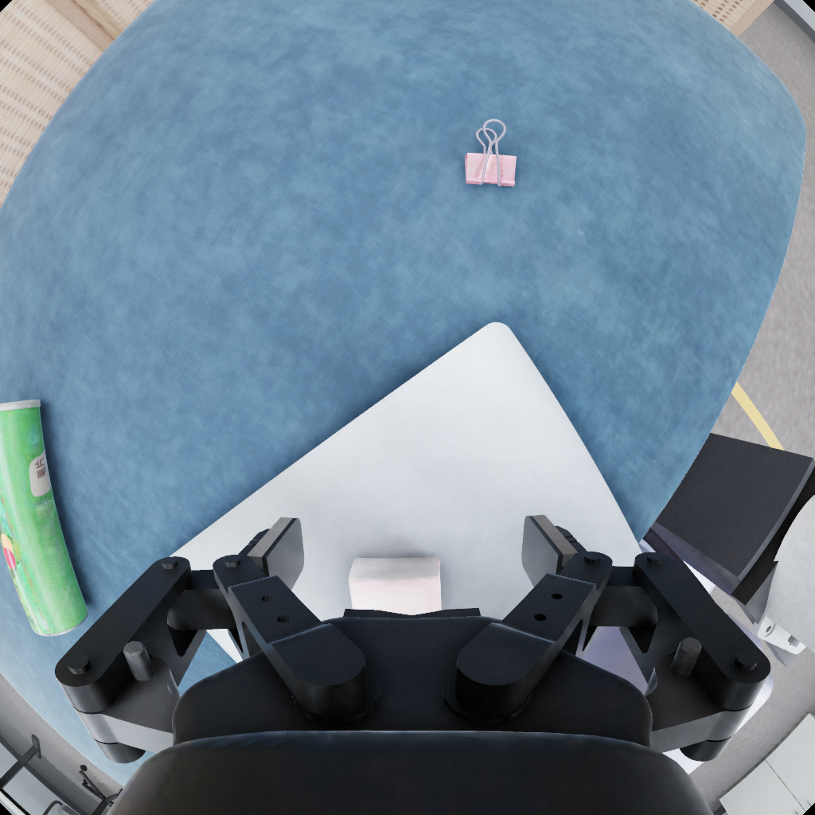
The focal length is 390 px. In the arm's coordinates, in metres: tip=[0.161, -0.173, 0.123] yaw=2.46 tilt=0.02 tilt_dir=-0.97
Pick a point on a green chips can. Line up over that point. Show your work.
Green chips can: at (29, 504)
Where the gripper would land: (415, 483)
Gap right in the image ≈ -0.313 m
Gap up in the image ≈ -0.030 m
Image right, in the arm's axes = (cos(yaw), sin(yaw)) = (cos(2.46), sin(2.46)) = (-0.777, 0.630)
Image up, in the arm's axes = (-sin(yaw), cos(yaw)) = (-0.630, -0.777)
Move = gap right × image right + gap up × image up = -0.313 × (-0.777, 0.630) + (-0.030) × (-0.630, -0.777) = (0.262, -0.174) m
New position = tip + move = (0.161, -0.173) + (0.262, -0.174) = (0.423, -0.347) m
Distance to move = √(0.262² + (-0.174)²) = 0.315 m
Already lined up (within 0.02 m)? 0.315 ≥ 0.02, so no
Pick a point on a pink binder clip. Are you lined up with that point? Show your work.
Pink binder clip: at (474, 165)
Where the gripper would land: (415, 483)
Gap right in the image ≈ 0.040 m
Gap up in the image ≈ 0.195 m
Image right, in the arm's axes = (cos(yaw), sin(yaw)) = (cos(2.46), sin(2.46)) = (-0.777, 0.630)
Image up, in the arm's axes = (-sin(yaw), cos(yaw)) = (-0.630, -0.777)
Move = gap right × image right + gap up × image up = 0.040 × (-0.777, 0.630) + 0.195 × (-0.630, -0.777) = (-0.154, -0.126) m
New position = tip + move = (0.161, -0.173) + (-0.154, -0.126) = (0.007, -0.299) m
Distance to move = √((-0.154)² + (-0.126)²) = 0.199 m
Lined up (within 0.02 m)? 0.199 ≥ 0.02, so no
